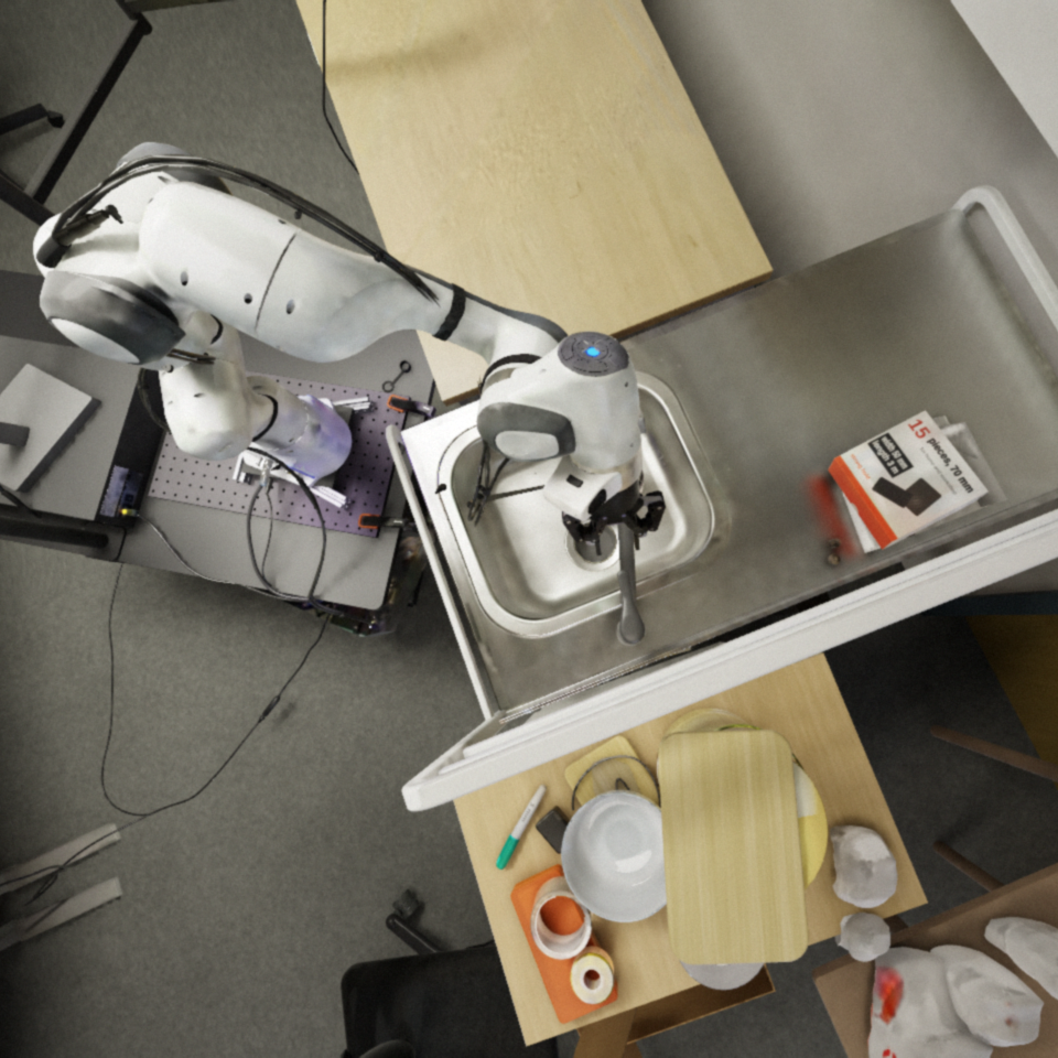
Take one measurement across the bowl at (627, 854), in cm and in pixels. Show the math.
Real size: about 17.9 cm
Edge pixels: (608, 791), (616, 921)
Size in pixels = sqrt((616 - 608)^2 + (921 - 791)^2) = 130 px
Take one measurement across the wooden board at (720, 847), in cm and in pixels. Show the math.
Real size: about 15.1 cm
Edge pixels: (663, 851), (799, 842)
Size in pixels = sqrt((799 - 663)^2 + (851 - 842)^2) = 136 px
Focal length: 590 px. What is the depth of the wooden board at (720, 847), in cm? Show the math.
Depth = focal length * real size / size in pixels = 590 * 15.1 / 136 = 65.5 cm
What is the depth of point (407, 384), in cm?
125.5
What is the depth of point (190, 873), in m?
1.862
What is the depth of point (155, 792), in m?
1.906
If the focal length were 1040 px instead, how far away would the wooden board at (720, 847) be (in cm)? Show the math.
Depth = focal length * real size / size in pixels = 1040 * 15.1 / 136 = 115.5 cm
